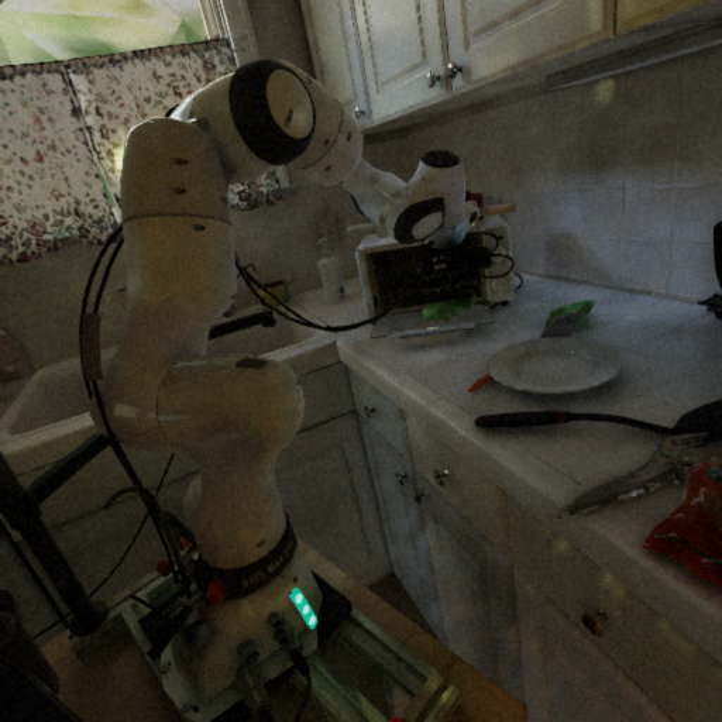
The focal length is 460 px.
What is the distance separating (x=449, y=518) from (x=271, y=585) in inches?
16.61

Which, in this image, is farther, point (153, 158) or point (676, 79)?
point (676, 79)

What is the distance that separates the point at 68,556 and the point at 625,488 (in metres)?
1.155

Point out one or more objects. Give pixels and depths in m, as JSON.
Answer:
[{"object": "white plate", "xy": [570, 363], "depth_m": 0.792}, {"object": "green snack pack", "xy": [460, 303], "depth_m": 1.028}, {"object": "long metallic utensil", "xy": [673, 474], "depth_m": 0.519}]

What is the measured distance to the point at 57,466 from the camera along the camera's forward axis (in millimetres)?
668

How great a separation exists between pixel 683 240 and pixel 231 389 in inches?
37.35

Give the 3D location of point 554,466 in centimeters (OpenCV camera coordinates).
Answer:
(24.4, 13.2, 57.5)

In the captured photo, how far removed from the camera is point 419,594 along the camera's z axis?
1262mm

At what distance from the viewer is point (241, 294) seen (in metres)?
1.636

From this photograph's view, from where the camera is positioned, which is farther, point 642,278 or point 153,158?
point 642,278

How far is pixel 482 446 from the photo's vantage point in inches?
25.22

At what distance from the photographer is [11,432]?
1069 millimetres

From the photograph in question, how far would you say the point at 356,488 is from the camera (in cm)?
131.7

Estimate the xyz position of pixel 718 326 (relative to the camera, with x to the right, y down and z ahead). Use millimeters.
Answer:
(646, -62, 825)

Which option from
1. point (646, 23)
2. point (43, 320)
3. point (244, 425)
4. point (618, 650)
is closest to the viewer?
point (244, 425)

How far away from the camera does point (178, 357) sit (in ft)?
1.615

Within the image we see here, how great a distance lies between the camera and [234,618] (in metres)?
0.537

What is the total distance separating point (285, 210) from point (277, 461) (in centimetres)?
90.4
